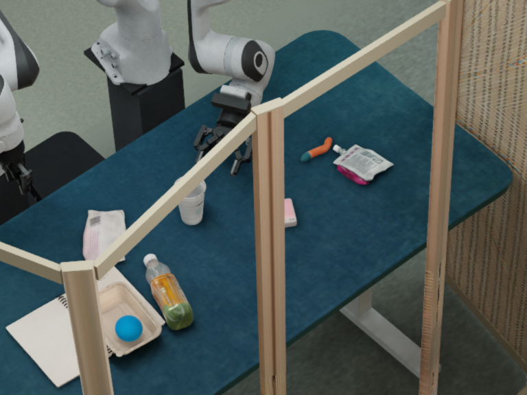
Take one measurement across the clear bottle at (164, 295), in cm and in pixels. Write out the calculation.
Real size ≈ 6.5 cm
Endpoints: (155, 300), (180, 287)
Size in the image = √((180 − 155)² + (300 − 287)²) = 28 px
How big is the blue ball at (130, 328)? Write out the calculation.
Real size ≈ 6.2 cm
Endpoints: (114, 328), (142, 328)
Size in the image = 142 − 114 = 28 px
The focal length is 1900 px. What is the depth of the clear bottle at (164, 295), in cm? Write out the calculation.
Distance from the camera = focal length × real size ÷ size in the image = 1900 × 6.5 ÷ 28 = 441.1 cm
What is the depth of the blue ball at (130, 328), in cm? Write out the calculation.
Distance from the camera = focal length × real size ÷ size in the image = 1900 × 6.2 ÷ 28 = 420.7 cm
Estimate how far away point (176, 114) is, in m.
4.942
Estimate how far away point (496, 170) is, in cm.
455.4
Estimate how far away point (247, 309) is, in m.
4.315
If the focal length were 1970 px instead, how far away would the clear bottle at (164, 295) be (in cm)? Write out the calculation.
Distance from the camera = focal length × real size ÷ size in the image = 1970 × 6.5 ÷ 28 = 457.3 cm
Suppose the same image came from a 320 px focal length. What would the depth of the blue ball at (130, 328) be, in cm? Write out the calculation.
Distance from the camera = focal length × real size ÷ size in the image = 320 × 6.2 ÷ 28 = 70.9 cm
